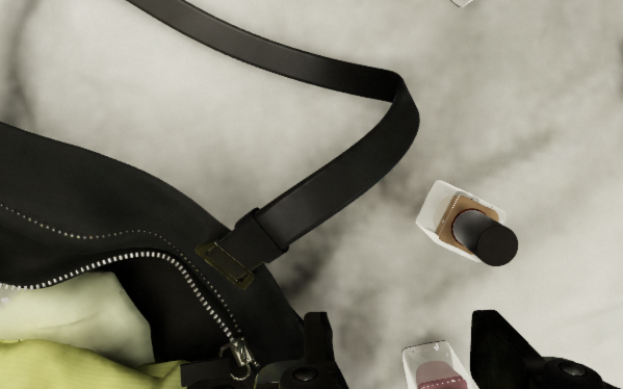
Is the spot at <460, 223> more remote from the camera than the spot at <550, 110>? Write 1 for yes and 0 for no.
0

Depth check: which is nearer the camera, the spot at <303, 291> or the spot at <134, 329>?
The spot at <134, 329>

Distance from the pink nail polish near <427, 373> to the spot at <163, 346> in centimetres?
14.0 cm

